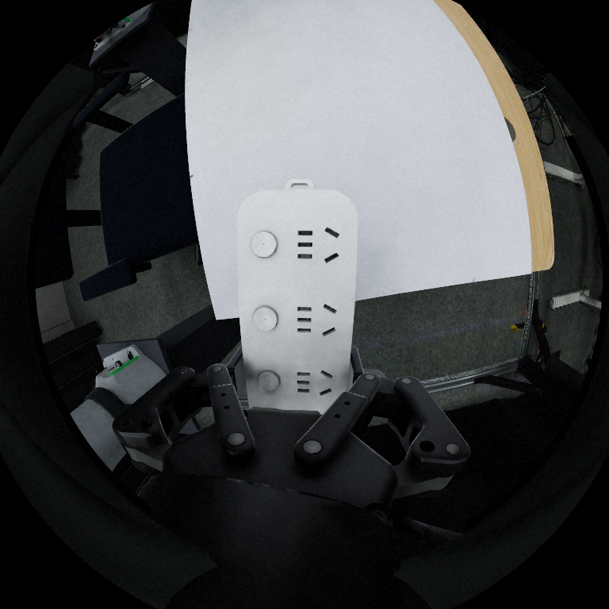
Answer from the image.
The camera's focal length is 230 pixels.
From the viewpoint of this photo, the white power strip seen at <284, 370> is 5.5 inches away.
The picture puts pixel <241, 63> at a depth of 8.4 inches.
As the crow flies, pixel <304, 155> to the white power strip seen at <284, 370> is 10.0 inches.
